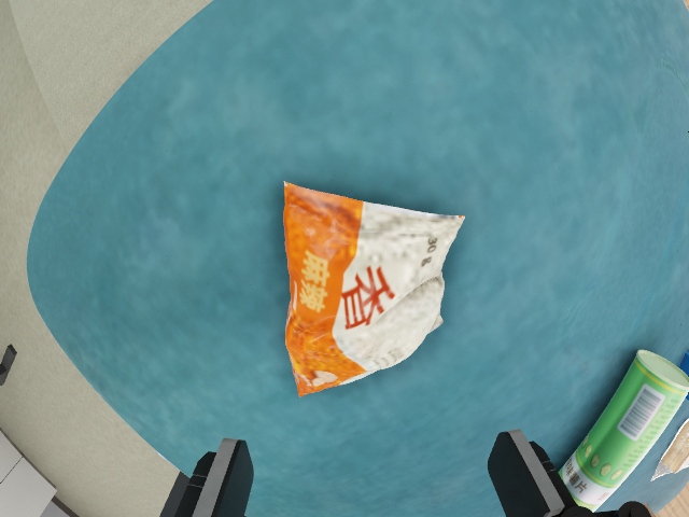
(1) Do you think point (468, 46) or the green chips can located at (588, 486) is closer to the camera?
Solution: point (468, 46)
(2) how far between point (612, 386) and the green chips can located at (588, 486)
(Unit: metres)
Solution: 0.101
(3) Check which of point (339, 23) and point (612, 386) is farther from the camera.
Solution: point (612, 386)
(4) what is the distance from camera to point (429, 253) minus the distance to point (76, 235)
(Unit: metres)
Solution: -0.030
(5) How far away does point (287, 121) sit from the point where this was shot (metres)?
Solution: 0.163
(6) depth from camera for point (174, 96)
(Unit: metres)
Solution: 0.156
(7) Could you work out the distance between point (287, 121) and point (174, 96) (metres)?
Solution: 0.073
